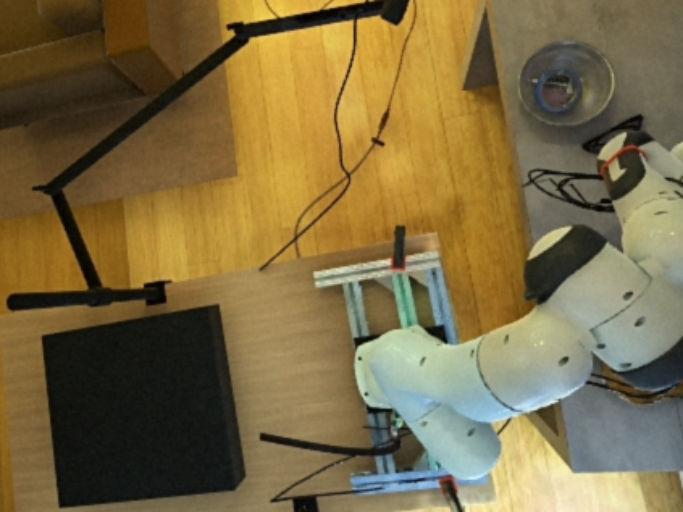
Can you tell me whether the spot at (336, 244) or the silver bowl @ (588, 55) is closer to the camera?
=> The closer one is the silver bowl @ (588, 55).
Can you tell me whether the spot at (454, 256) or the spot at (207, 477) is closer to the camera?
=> The closer one is the spot at (207, 477).
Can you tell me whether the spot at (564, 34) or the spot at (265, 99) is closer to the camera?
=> The closer one is the spot at (564, 34).
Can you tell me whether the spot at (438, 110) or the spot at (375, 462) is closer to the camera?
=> The closer one is the spot at (375, 462).
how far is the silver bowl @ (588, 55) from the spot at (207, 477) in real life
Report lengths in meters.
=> ~1.29 metres
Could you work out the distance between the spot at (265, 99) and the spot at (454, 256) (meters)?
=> Straight line: 0.98 metres.
